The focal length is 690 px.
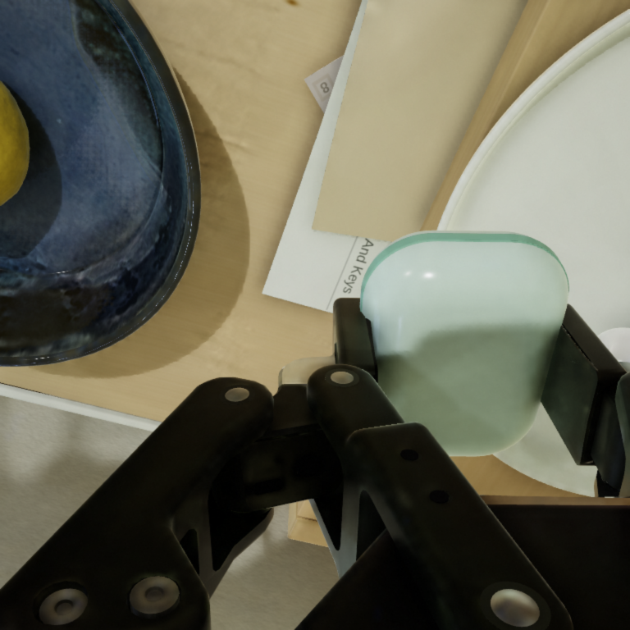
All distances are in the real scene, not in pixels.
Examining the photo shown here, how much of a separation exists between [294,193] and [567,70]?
0.13 m

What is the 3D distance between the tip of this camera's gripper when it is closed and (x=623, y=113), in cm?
14.8

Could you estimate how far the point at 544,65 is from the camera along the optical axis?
25.8cm

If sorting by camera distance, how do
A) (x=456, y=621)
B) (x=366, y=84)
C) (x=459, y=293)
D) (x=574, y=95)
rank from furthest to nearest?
(x=366, y=84) → (x=574, y=95) → (x=459, y=293) → (x=456, y=621)

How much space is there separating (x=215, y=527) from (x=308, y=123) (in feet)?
0.74

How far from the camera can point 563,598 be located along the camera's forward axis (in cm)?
8.0

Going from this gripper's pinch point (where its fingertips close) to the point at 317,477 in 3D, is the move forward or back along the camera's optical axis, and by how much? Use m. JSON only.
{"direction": "back", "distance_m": 0.048}

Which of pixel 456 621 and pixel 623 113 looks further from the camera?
pixel 623 113

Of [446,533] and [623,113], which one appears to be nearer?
[446,533]

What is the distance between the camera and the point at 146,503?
0.296ft

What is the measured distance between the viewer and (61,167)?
306 mm

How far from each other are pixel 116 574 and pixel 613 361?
0.332 feet

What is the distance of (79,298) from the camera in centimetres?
31.2

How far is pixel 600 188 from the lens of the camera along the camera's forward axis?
0.28 metres

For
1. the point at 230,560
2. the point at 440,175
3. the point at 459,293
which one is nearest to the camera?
the point at 230,560

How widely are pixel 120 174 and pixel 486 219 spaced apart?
0.523 feet

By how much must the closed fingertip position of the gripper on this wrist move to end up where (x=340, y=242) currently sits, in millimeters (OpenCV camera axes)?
(-21, -39, 164)

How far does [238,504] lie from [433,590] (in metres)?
0.05

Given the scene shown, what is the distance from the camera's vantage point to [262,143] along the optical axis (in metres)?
0.31

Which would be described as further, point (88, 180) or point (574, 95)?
point (88, 180)

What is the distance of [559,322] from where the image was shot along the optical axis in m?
0.15

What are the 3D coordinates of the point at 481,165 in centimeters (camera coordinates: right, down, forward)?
(6.5, -5.8, 26.6)

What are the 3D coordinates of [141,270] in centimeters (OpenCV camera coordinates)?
(-7.5, -1.9, 29.8)

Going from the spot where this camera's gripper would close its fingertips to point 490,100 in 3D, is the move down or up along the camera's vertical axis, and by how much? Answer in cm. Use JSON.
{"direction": "up", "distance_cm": 9.0}

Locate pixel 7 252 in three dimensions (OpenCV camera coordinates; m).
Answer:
(-0.144, -0.029, 0.323)

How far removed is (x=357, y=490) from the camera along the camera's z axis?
0.325 feet
